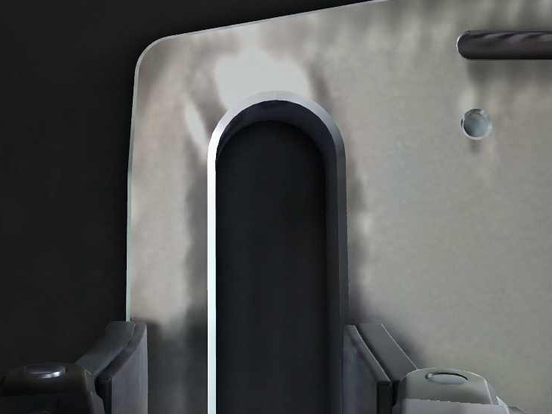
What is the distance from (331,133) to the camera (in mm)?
167

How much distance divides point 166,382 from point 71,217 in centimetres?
4.7

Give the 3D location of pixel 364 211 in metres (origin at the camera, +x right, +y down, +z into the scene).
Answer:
(0.018, 0.001, 0.164)

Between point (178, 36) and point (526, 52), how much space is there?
3.17 inches

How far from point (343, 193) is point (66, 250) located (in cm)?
6.4

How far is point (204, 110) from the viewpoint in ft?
0.539

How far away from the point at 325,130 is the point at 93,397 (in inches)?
4.08

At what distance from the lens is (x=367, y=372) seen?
4.68 inches

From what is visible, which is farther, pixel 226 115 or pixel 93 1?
pixel 93 1

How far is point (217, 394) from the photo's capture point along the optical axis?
0.579ft

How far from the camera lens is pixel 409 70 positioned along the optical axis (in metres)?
0.169

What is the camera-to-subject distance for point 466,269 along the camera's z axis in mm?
164

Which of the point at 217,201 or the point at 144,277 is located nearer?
the point at 144,277

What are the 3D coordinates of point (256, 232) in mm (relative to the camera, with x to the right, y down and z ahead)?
(-4, 6, 182)

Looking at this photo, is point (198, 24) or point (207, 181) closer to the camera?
point (207, 181)

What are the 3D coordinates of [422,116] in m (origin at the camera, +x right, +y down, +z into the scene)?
(0.031, -0.019, 0.168)

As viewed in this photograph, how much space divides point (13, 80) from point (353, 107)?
0.079 m

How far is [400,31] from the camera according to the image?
0.169 meters

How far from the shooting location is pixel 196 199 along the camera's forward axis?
0.162 meters

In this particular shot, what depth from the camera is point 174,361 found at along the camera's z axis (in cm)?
15.7

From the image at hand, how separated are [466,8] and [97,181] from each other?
0.090 m
